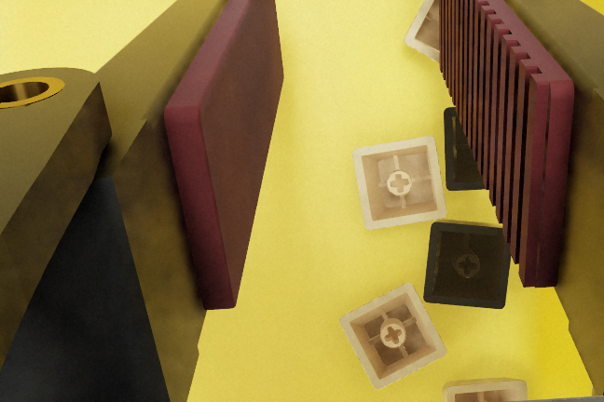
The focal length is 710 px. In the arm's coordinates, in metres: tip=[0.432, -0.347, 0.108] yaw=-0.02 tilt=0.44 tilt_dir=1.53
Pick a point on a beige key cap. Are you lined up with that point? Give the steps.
Beige key cap: pixel (391, 200)
Spot straight below the gripper: (357, 48)
Error right in the picture: about 0.006 m
Error up in the picture: about -0.034 m
Picture right, in the arm's axes = (cos(yaw), sin(yaw)) = (cos(-0.02), sin(-0.02)) = (1.000, -0.020)
Picture up, in the arm's axes = (-sin(yaw), cos(yaw)) = (0.020, 1.000)
Move = error right * picture right + error up * picture up = 0.006 * (1.000, -0.020) + (-0.034) * (0.020, 1.000) = (0.005, -0.034) m
New position = tip + move = (0.432, -0.347) + (0.005, -0.034) = (0.437, -0.381) m
Distance to move = sqrt(0.005^2 + (-0.034)^2) = 0.034 m
Lined up (within 0.02 m)? 0.034 >= 0.02, so no
